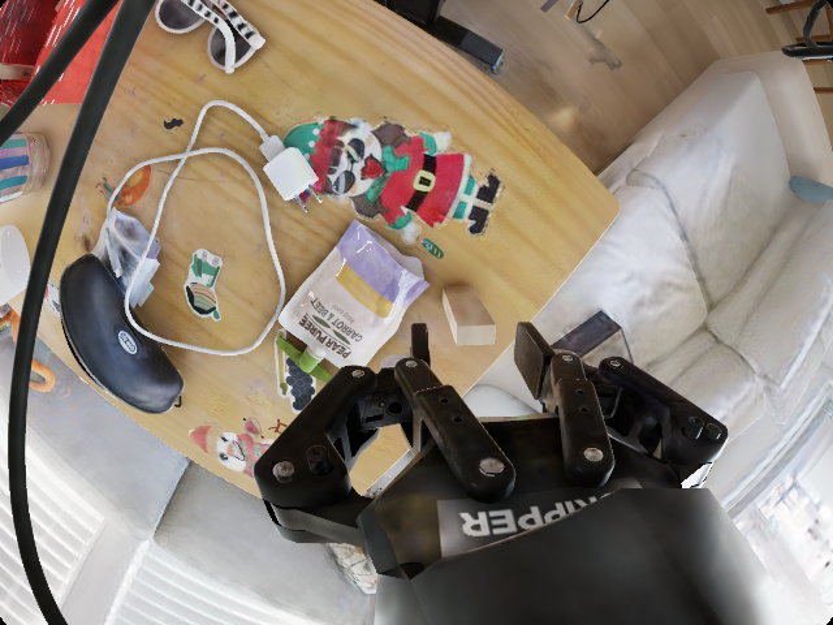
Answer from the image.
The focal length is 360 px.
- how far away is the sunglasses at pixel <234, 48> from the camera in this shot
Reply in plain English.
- Roughly 7.6 inches from the viewpoint.
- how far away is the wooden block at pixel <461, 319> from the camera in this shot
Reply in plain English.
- Roughly 8.8 inches from the viewpoint.
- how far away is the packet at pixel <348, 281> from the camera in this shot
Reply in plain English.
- Roughly 10.1 inches from the viewpoint.
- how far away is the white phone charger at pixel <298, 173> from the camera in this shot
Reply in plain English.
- Roughly 8.6 inches from the viewpoint.
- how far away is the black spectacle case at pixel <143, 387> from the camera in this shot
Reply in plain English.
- Roughly 9.2 inches from the viewpoint.
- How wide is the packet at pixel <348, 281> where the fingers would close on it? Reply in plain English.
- I'd estimate 3.1 inches.
